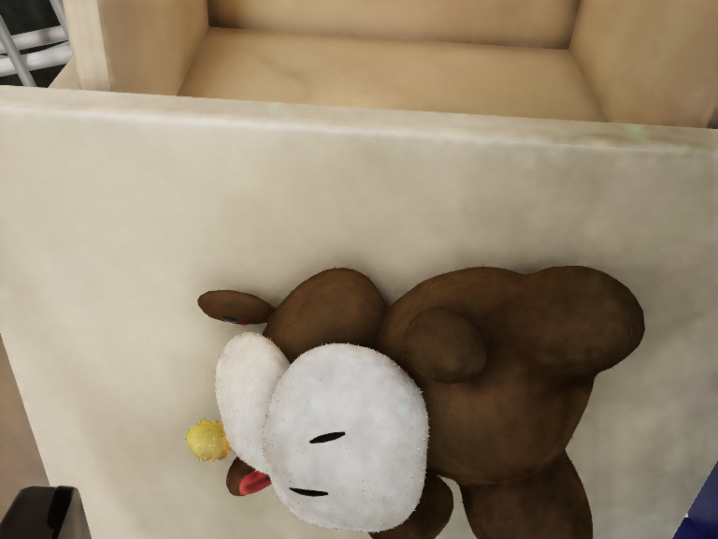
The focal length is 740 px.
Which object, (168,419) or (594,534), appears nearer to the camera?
(168,419)

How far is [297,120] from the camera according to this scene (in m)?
0.114

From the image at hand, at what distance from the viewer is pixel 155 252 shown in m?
0.128

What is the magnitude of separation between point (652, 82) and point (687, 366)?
0.189 feet

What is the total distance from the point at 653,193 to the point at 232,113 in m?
0.069

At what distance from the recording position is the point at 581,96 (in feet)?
0.606

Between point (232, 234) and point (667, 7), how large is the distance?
0.315ft

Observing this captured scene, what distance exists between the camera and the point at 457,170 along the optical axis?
0.386ft

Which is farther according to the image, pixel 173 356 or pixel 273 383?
pixel 173 356

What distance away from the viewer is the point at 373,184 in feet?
0.392

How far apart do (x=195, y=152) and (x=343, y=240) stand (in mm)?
29

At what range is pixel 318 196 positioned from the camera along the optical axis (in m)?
0.121

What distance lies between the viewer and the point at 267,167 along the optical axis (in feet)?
0.386

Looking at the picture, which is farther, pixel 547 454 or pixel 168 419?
pixel 168 419

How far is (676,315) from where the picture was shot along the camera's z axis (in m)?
0.136

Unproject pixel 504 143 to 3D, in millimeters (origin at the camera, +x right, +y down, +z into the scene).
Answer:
(23, -20, 115)

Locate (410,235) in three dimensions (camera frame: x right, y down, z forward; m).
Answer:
(0.009, -0.006, 0.126)
